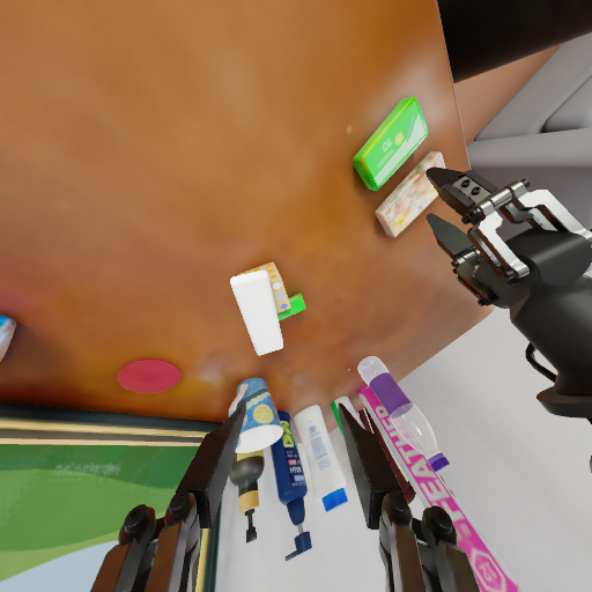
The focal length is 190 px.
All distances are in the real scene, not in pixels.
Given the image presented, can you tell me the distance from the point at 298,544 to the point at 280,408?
22.8cm

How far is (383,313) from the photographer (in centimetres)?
41.9

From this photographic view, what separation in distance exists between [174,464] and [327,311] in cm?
41.4

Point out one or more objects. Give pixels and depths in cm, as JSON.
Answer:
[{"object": "clear water bottle", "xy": [407, 414], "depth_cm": 37.8}, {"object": "white rectangular block", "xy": [256, 306], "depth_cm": 23.1}, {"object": "white shampoo bottle", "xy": [331, 487], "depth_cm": 41.8}, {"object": "floral rectangular box", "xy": [392, 209], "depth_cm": 26.7}, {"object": "dark blue pump bottle", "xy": [288, 449], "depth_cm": 43.8}, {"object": "green tissue pack", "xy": [412, 123], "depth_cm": 21.3}]

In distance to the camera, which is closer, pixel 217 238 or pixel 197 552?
pixel 197 552

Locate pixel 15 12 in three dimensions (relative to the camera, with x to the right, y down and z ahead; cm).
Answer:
(-18.8, -19.1, 12.7)

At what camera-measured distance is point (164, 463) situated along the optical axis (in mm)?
353

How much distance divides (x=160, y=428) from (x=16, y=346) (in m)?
0.250

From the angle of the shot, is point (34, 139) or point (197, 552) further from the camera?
point (34, 139)

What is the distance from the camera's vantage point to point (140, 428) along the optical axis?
0.349 m

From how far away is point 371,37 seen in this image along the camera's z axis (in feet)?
0.597

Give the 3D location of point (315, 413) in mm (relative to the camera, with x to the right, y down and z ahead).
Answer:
(54, 334, 537)

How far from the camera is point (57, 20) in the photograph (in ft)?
0.435

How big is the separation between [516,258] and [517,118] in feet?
4.841

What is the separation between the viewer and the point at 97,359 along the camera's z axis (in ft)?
0.918

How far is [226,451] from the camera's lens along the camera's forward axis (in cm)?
9.8

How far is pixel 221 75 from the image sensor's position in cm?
16.8

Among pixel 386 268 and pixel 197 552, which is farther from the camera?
pixel 386 268
